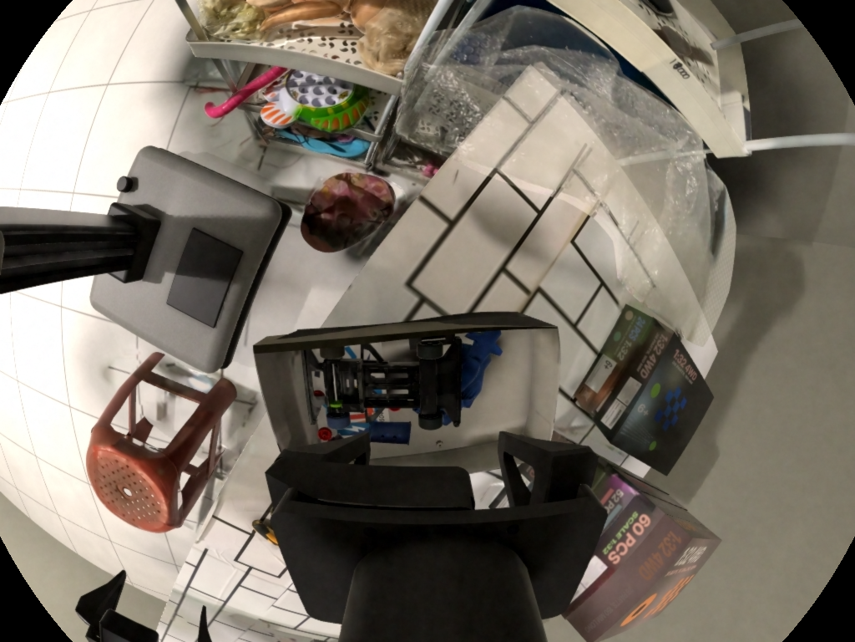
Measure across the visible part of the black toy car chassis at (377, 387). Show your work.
Real span ≈ 13.9 cm
Endpoints: (305, 394), (461, 381)
Apparent span = √((461 - 305)² + (394 - 381)²) = 157 px
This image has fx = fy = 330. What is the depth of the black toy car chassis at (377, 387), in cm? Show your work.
Depth = focal length · real span / apparent span = 330 · 13.9 / 157 = 29.2 cm
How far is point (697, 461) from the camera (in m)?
0.600
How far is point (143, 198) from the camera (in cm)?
55.7
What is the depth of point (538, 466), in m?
0.118
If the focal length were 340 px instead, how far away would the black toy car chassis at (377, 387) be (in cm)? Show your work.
Depth = focal length · real span / apparent span = 340 · 13.9 / 157 = 30.1 cm
